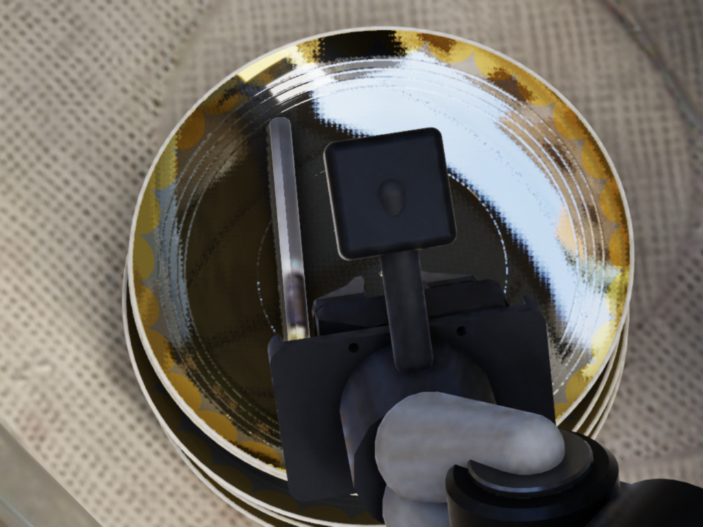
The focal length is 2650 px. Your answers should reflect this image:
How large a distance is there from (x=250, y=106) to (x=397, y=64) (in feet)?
0.21

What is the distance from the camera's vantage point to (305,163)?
1125mm

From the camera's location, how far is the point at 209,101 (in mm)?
1118

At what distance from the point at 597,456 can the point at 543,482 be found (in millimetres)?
28

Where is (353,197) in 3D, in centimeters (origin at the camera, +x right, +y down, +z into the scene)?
(0.1, -2.3, 92.8)

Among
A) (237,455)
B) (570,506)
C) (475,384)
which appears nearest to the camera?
(570,506)

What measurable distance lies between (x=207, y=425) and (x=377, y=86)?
6.74 inches

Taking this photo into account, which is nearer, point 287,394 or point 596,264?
point 287,394

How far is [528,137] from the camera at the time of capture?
1118 mm

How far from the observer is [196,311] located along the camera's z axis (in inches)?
43.10

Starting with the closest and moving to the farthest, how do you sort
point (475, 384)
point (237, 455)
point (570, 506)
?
point (570, 506), point (475, 384), point (237, 455)

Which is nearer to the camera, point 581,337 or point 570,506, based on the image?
point 570,506

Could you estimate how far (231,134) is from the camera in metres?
1.12

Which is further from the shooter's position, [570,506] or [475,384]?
[475,384]

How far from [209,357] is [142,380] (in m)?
0.03

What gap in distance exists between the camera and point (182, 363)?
3.539 ft

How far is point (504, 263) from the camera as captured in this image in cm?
110.6

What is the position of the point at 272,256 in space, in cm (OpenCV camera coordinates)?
(-3.3, -0.3, 111.2)

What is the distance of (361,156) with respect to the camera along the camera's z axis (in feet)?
3.05

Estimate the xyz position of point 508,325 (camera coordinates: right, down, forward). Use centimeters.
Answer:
(5.7, 2.3, 96.8)

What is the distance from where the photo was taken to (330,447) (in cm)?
98.2

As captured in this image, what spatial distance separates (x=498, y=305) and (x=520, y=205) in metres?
0.15

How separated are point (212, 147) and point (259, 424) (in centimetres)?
12.5
